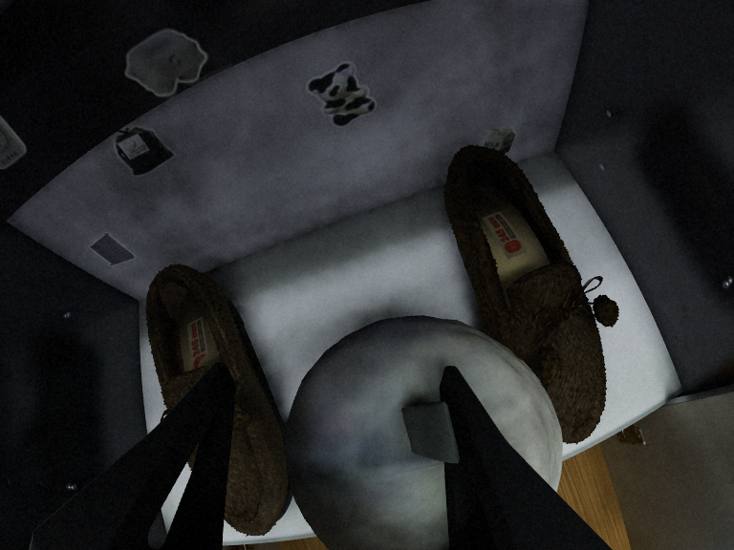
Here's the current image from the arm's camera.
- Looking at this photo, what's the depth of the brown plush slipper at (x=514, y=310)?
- Around 22.2cm.
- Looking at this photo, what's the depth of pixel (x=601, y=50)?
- Around 20.4cm.
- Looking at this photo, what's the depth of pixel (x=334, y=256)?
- Around 34.7cm.
